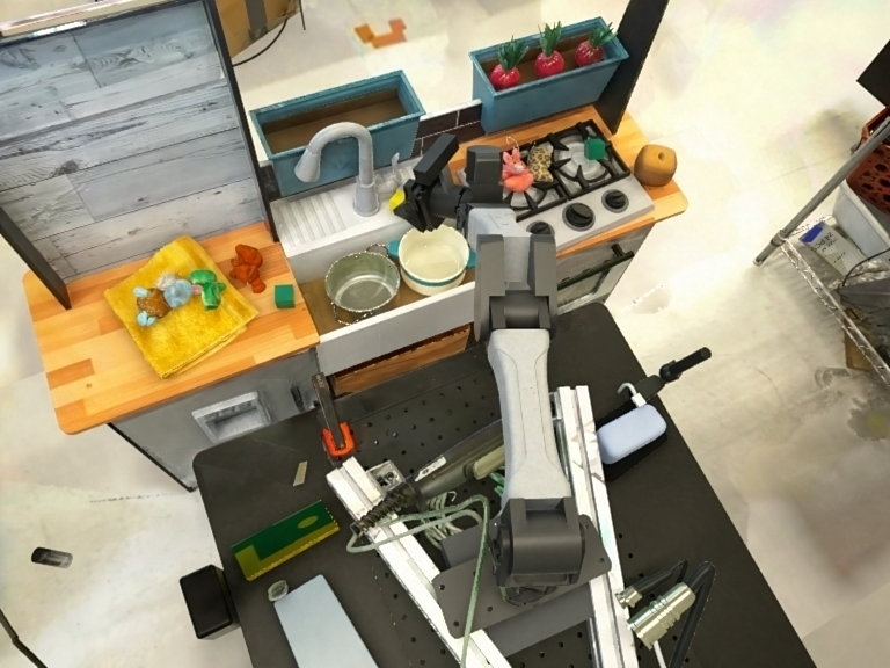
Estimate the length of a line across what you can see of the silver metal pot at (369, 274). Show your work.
Physical size: about 12.9 cm
Opposite edges: (328, 296), (398, 271)
Apparent size = sqrt((398 - 328)^2 + (296 - 271)^2) = 74 px
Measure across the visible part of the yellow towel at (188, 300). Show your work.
Physical size: about 17.2 cm
Opposite edges: (133, 342), (223, 274)
Apparent size = sqrt((223 - 133)^2 + (342 - 274)^2) = 113 px
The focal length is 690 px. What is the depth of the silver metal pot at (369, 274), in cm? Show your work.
Distance = focal length * physical size / apparent size = 690 * 12.9 / 74 = 120.3 cm
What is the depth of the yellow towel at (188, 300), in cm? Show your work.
Distance = focal length * physical size / apparent size = 690 * 17.2 / 113 = 105.0 cm
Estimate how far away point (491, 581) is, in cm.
76.8
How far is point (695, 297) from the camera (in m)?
1.87
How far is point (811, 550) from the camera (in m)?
1.61
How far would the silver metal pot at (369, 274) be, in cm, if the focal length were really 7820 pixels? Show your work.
Distance = focal length * physical size / apparent size = 7820 * 12.9 / 74 = 1363.2 cm
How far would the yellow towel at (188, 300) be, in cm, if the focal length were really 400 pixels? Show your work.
Distance = focal length * physical size / apparent size = 400 * 17.2 / 113 = 60.9 cm
